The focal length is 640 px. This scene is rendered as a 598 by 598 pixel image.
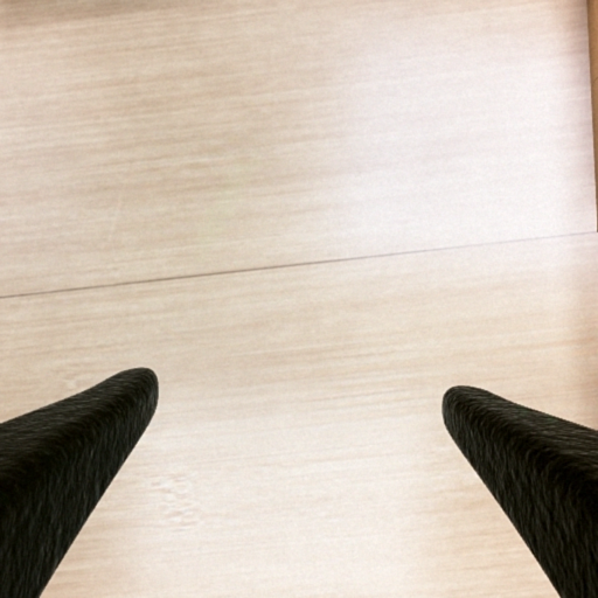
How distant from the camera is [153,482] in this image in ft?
0.743

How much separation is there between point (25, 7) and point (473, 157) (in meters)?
0.152

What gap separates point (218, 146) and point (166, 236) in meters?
0.034

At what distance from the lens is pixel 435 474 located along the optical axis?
22.6cm

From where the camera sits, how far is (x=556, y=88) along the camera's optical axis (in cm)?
20.8

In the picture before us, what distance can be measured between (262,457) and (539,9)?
0.568 ft

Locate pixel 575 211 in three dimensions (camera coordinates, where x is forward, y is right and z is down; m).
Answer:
(0.213, 0.091, -0.029)

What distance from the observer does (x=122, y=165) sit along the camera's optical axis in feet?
0.694

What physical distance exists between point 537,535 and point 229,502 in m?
0.162

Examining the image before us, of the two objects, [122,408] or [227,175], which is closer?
[122,408]

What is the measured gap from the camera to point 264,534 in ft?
0.752

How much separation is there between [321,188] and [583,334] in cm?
10.2

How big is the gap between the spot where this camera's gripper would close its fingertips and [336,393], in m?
0.093

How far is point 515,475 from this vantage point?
3.46 inches

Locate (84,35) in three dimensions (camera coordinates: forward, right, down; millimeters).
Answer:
(206, -69, -84)

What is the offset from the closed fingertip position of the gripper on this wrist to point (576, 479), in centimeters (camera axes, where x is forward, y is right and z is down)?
(-5.9, 3.1, 0.1)

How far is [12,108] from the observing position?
0.209 m

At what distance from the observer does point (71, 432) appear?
0.086 metres

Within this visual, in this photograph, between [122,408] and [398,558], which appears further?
[398,558]

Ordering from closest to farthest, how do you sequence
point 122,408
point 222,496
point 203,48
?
point 122,408
point 203,48
point 222,496

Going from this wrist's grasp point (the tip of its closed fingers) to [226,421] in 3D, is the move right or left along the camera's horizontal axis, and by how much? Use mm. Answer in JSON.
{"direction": "left", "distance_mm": 26}

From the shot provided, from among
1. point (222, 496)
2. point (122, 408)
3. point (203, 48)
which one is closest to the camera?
point (122, 408)

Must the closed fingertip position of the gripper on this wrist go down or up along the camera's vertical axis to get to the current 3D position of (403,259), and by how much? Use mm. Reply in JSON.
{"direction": "up", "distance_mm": 32}

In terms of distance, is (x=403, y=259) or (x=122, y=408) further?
(x=403, y=259)

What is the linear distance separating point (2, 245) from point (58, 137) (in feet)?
0.134

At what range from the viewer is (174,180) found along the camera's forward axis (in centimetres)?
21.2

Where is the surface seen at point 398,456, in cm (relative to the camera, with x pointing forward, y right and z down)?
(22.5, 3.5, 5.5)
